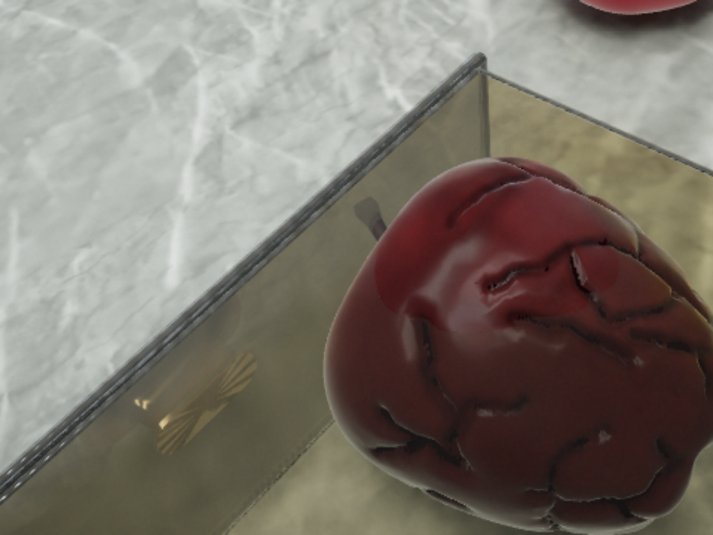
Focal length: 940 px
| depth to pixel [412, 3] | 29.8 cm |
| closest to lens, pixel [192, 28] or pixel [432, 315] | pixel [432, 315] |
| est. distance the dark red brown fruit at [496, 262] to pixel [98, 37] | 20.9 cm |
| camera range to pixel [113, 165] | 27.0 cm |
| less depth (pixel [575, 237] vs pixel [98, 37]) | pixel [575, 237] |
| the dark red brown fruit at [496, 262] camera distance | 14.6 cm |
| distance camera to pixel [523, 269] | 14.5 cm |
| true distance pixel [575, 237] to pixel [412, 3] | 16.9 cm |
